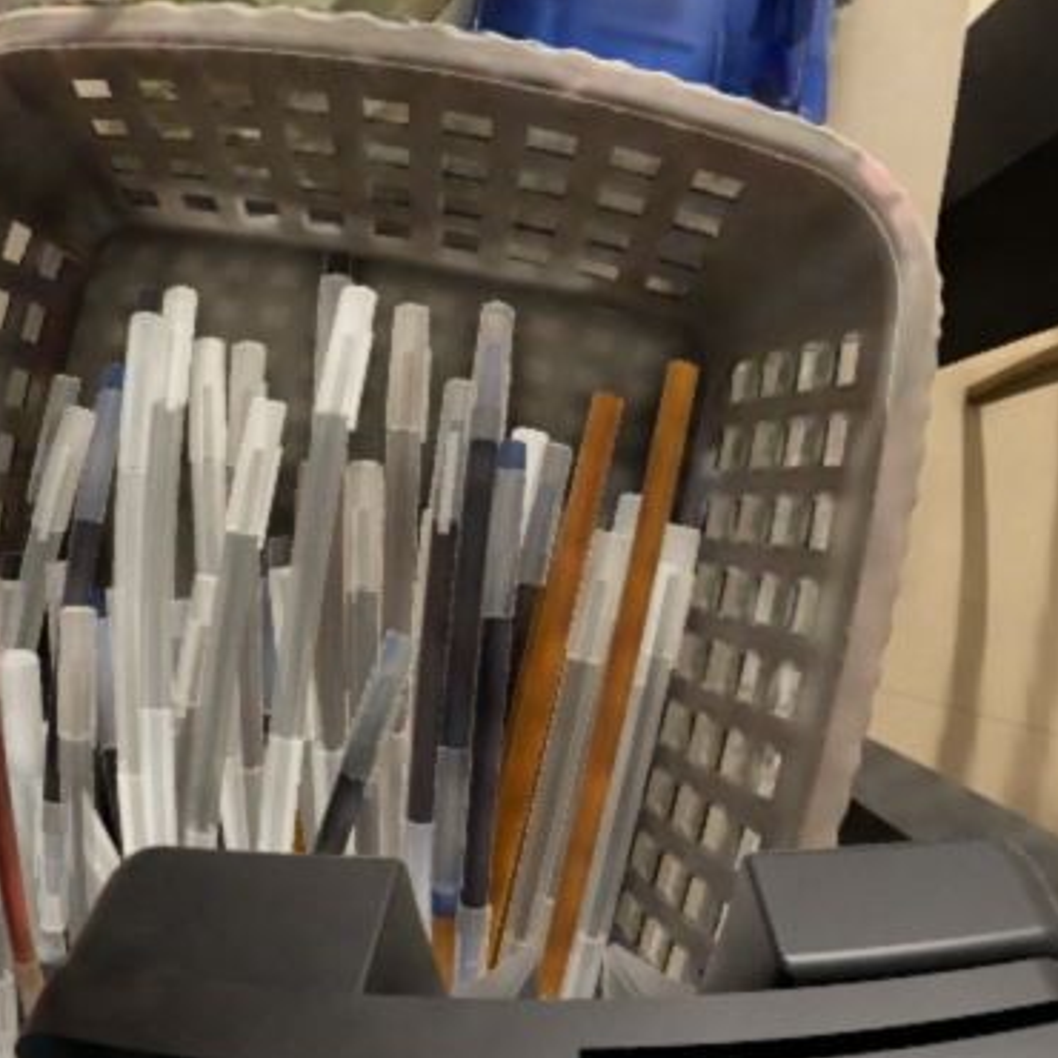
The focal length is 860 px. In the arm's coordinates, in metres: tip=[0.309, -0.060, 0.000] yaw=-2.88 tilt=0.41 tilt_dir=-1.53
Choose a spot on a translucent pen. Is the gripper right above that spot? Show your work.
Translucent pen: pixel (290, 753)
Spot straight below the gripper: (551, 869)
Gap right in the picture: about -0.059 m
Gap up in the picture: about 0.033 m
Picture right, in the arm's axes = (cos(yaw), sin(yaw)) = (cos(-2.88), sin(-2.88)) = (-0.966, -0.259)
Picture up, in the arm's axes = (-sin(yaw), cos(yaw)) = (0.259, -0.966)
Move = gap right * picture right + gap up * picture up = -0.059 * (-0.966, -0.259) + 0.033 * (0.259, -0.966) = (0.066, -0.017) m
Goal = tip + move = (0.309, -0.060) + (0.066, -0.017) = (0.375, -0.077) m
Length of the move = sqrt(0.066^2 + (-0.017)^2) = 0.068 m
Lined up (within 0.02 m)? 0.068 >= 0.02, so no
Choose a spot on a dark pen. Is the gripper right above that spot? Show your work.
Dark pen: pixel (476, 473)
Spot straight below the gripper: (551, 869)
Gap right in the picture: about -0.016 m
Gap up in the picture: about 0.094 m
Picture right, in the arm's axes = (cos(yaw), sin(yaw)) = (cos(-2.88), sin(-2.88)) = (-0.966, -0.259)
Picture up, in the arm's axes = (-sin(yaw), cos(yaw)) = (0.259, -0.966)
Move = gap right * picture right + gap up * picture up = -0.016 * (-0.966, -0.259) + 0.094 * (0.259, -0.966) = (0.040, -0.087) m
Goal = tip + move = (0.309, -0.060) + (0.040, -0.087) = (0.349, -0.147) m
Length of the move = sqrt(0.040^2 + (-0.087)^2) = 0.096 m
Lined up (within 0.02 m)? 0.096 >= 0.02, so no
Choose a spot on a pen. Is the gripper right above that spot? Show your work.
Pen: pixel (138, 636)
Spot straight below the gripper: (551, 869)
Gap right in the picture: about -0.098 m
Gap up in the picture: about 0.059 m
Picture right, in the arm's axes = (cos(yaw), sin(yaw)) = (cos(-2.88), sin(-2.88)) = (-0.966, -0.259)
Picture up, in the arm's axes = (-sin(yaw), cos(yaw)) = (0.259, -0.966)
Move = gap right * picture right + gap up * picture up = -0.098 * (-0.966, -0.259) + 0.059 * (0.259, -0.966) = (0.110, -0.032) m
Goal = tip + move = (0.309, -0.060) + (0.110, -0.032) = (0.419, -0.092) m
Length of the move = sqrt(0.110^2 + (-0.032)^2) = 0.115 m
Lined up (within 0.02 m)? 0.115 >= 0.02, so no
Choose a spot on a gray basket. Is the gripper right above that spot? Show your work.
Gray basket: pixel (827, 247)
Spot straight below the gripper: (551, 869)
Gap right in the picture: about 0.053 m
Gap up in the picture: about 0.138 m
Picture right, in the arm's axes = (cos(yaw), sin(yaw)) = (cos(-2.88), sin(-2.88)) = (-0.966, -0.259)
Picture up, in the arm's axes = (-sin(yaw), cos(yaw)) = (0.259, -0.966)
Move = gap right * picture right + gap up * picture up = 0.053 * (-0.966, -0.259) + 0.138 * (0.259, -0.966) = (-0.015, -0.147) m
Goal = tip + move = (0.309, -0.060) + (-0.015, -0.147) = (0.294, -0.207) m
Length of the move = sqrt((-0.015)^2 + (-0.147)^2) = 0.148 m
Lined up (within 0.02 m)? 0.148 >= 0.02, so no
